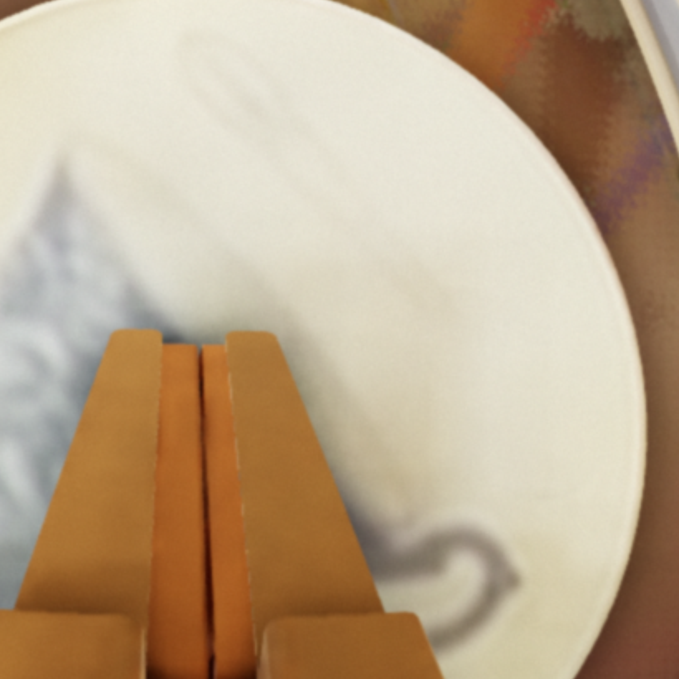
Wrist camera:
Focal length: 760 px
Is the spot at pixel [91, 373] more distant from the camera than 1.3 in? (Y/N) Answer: Y
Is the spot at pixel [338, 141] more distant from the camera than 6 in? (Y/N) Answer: N
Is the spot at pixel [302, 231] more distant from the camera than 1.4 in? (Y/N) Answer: Y
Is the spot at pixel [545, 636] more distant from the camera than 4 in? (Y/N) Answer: N
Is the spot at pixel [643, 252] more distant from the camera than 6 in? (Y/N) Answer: N
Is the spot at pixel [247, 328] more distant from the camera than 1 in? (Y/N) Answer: Y
